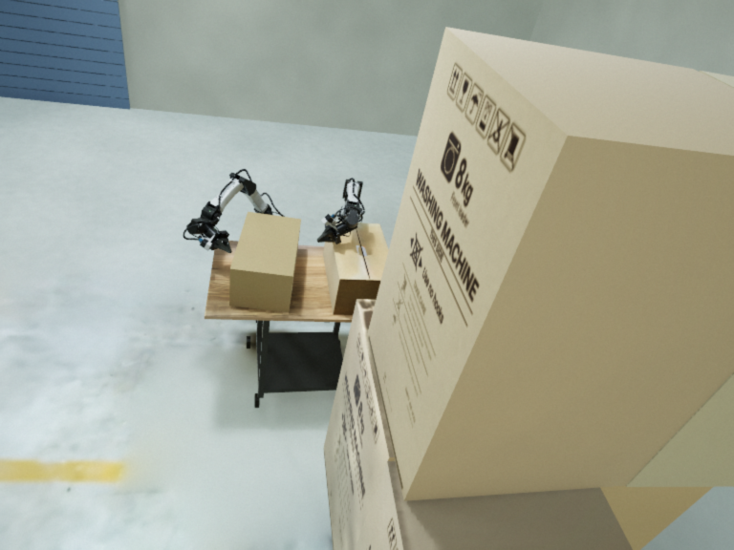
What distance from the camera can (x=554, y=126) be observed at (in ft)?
2.323

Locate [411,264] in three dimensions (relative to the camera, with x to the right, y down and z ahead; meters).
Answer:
(0.117, -0.029, 1.302)

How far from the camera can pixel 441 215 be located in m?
1.115

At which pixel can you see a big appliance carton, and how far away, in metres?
(527, 199), 0.771 metres

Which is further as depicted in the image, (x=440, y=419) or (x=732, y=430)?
(x=732, y=430)

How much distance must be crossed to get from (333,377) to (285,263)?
2.873 ft

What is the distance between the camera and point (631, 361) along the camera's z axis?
1.045 meters

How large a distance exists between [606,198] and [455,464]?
746 millimetres

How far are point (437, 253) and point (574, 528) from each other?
837 mm

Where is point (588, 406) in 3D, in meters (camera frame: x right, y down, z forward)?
(0.505, 0.300, 1.131)

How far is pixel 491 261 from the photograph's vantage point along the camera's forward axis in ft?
2.869

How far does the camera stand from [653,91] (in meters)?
0.997

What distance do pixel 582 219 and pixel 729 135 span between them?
0.317 m

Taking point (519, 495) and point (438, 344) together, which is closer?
point (438, 344)

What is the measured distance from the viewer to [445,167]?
1.099m

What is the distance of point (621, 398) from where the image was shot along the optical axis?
1.133 m

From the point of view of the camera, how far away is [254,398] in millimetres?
2781

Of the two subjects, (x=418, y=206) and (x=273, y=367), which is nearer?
(x=418, y=206)
